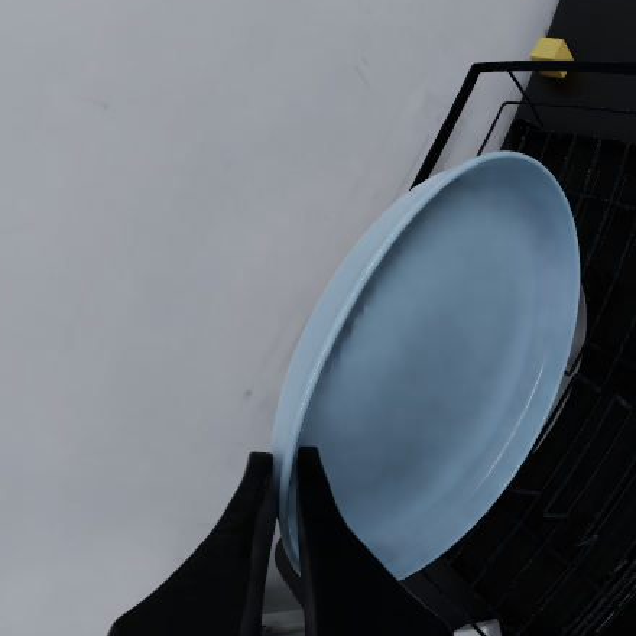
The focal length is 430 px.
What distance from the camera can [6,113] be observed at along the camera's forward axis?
0.796ft

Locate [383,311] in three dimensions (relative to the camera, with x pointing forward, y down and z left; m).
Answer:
(0.131, -0.002, -0.020)

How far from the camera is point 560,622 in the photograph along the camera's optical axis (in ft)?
0.78

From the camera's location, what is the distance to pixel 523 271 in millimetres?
184

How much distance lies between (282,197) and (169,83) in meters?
0.15

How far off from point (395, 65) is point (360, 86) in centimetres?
5.4

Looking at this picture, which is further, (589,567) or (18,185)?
(18,185)

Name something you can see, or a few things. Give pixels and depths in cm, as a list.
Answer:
- black dish rack (536, 581): 26.5 cm

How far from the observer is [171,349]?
39.3 cm

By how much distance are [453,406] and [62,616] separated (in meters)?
0.63

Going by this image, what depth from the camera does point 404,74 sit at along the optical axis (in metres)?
0.41

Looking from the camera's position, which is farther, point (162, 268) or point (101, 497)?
point (101, 497)

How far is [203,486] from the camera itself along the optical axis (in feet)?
1.56

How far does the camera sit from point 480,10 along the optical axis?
0.43m

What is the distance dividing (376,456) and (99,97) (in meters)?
0.32

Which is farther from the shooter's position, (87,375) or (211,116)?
(87,375)

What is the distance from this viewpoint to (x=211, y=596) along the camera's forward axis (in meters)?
0.06

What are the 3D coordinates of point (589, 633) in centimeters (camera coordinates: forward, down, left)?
(22.3, 24.1, -21.1)
